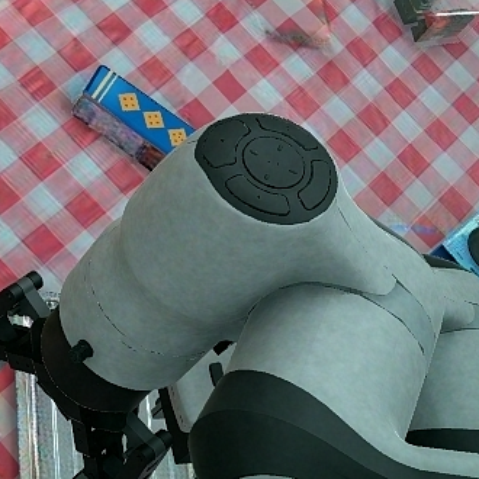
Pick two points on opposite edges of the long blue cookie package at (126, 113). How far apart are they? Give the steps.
Physical span ≈ 5.6 cm
Endpoints: (108, 139), (142, 92)
Span in pixels = √((142 − 108)² + (139 − 92)²) = 58 px
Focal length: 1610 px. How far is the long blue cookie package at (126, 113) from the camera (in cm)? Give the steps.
Distance = focal length × physical span ÷ span in pixels = 1610 × 5.6 ÷ 58 = 155.4 cm
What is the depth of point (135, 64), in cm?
163.9
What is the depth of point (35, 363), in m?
0.970
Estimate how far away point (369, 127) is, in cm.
172.8
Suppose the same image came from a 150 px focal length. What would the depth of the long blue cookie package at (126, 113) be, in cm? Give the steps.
Distance = focal length × physical span ÷ span in pixels = 150 × 5.6 ÷ 58 = 14.5 cm
